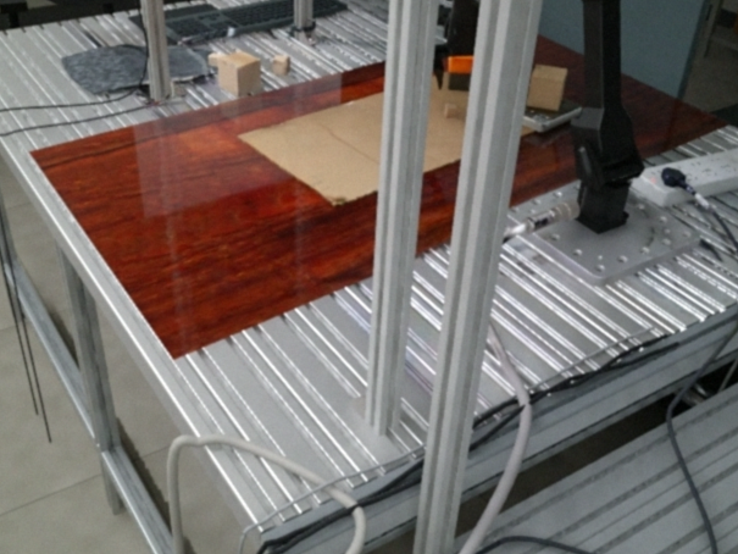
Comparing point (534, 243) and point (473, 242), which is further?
point (534, 243)

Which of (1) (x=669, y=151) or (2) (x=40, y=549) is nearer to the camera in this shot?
(1) (x=669, y=151)

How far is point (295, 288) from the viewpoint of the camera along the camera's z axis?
3.807 ft

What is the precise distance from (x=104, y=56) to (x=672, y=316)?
1227 mm

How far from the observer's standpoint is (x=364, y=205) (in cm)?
134.4

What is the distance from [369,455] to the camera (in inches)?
36.47

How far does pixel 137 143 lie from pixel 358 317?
60.2cm

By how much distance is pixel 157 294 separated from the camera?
113.5 cm

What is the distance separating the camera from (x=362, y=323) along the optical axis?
1122mm

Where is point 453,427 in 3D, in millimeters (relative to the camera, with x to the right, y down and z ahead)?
(78, 139, 789)

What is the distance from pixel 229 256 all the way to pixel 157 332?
186 mm

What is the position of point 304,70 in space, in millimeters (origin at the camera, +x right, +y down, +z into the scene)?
(-135, -430, 1777)

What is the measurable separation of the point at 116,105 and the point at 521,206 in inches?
31.85

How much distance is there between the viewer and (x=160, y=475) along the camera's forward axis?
6.041ft

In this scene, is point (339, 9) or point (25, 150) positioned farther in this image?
point (339, 9)

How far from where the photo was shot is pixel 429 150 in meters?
1.50

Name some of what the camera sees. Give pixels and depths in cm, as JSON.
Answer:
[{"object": "cardboard sheet", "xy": [351, 173], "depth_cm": 141.7}, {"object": "dark grey cloth", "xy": [117, 64], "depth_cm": 171.4}, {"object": "black keyboard", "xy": [183, 26], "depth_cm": 189.9}, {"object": "big wooden block", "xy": [244, 79], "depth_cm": 164.8}]

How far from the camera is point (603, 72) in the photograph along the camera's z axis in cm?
119.1
